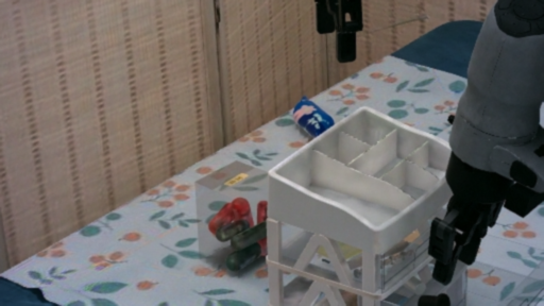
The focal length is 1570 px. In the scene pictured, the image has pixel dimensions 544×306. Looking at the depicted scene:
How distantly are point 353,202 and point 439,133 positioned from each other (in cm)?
61.4

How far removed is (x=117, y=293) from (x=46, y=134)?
44.8 centimetres

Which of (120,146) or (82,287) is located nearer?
(82,287)

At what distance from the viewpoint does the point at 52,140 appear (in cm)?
241.5

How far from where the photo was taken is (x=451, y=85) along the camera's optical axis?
2.585 m

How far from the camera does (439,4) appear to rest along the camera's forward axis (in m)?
2.967

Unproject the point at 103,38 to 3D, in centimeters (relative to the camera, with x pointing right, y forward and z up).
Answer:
(-26.0, 242.9, 17.7)

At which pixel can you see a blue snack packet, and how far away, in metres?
(301, 112), 2.432 metres

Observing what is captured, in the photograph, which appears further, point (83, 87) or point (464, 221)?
point (83, 87)

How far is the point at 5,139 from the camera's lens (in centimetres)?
235.2

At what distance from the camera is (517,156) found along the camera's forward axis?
1638 mm

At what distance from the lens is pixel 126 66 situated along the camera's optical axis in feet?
8.128

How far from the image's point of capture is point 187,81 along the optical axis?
2.577 meters

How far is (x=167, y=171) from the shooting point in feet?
8.541

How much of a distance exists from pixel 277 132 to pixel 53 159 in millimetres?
350

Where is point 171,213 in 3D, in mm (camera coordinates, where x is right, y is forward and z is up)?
(-142, 2224, -85)

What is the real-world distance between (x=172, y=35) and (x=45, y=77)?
0.823ft

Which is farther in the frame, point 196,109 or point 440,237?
point 196,109
